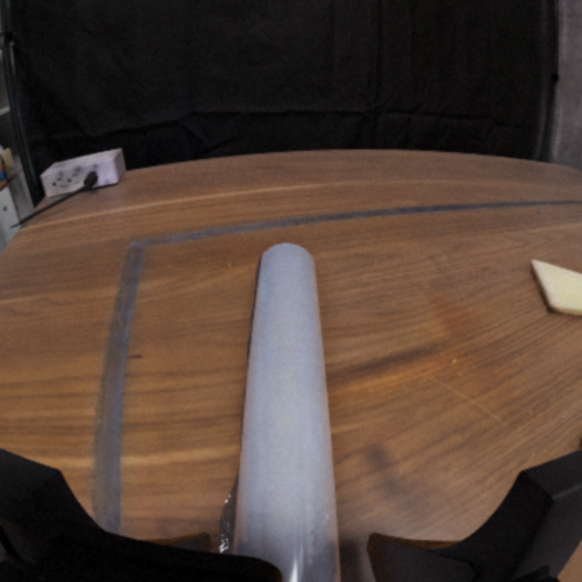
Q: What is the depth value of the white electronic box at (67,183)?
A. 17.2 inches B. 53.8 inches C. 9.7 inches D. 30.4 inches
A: A. 17.2 inches
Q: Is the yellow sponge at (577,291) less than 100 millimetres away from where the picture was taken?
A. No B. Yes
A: A. No
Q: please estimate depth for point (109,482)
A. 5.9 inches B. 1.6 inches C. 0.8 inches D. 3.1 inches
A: A. 5.9 inches
